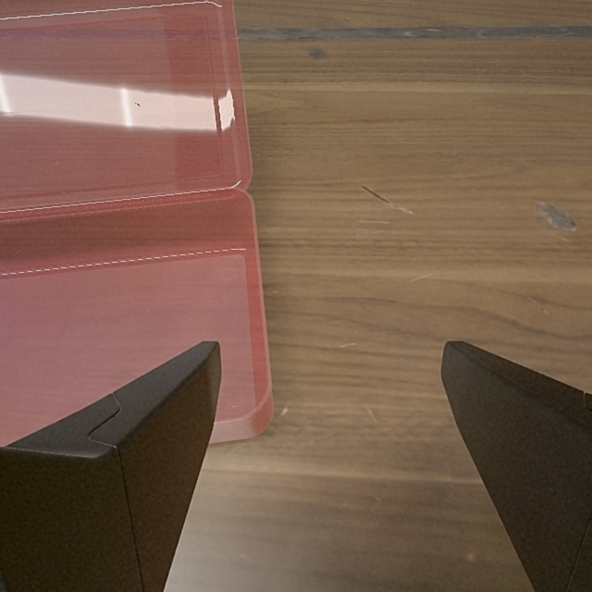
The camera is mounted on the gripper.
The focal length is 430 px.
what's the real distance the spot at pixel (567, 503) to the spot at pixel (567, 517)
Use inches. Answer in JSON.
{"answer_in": 0.1}
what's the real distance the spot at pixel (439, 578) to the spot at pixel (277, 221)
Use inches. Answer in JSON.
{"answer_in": 7.7}
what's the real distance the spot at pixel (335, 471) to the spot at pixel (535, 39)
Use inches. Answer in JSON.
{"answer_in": 15.6}
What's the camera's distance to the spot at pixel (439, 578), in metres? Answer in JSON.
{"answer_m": 0.167}
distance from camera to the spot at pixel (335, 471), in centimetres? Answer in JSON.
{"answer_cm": 18.8}
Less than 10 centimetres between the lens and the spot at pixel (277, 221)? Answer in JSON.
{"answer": false}
